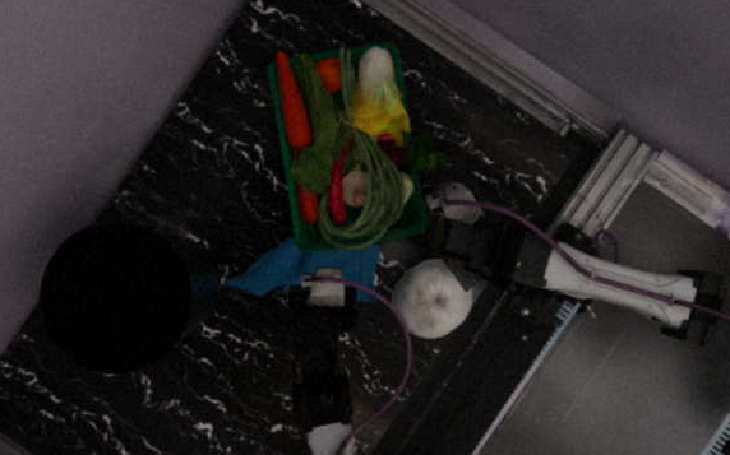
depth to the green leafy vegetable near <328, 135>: 113.5 cm.
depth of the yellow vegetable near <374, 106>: 109.7 cm.
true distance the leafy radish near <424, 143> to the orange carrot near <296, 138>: 23.3 cm.
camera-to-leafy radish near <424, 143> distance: 112.4 cm.
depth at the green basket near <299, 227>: 114.0 cm.
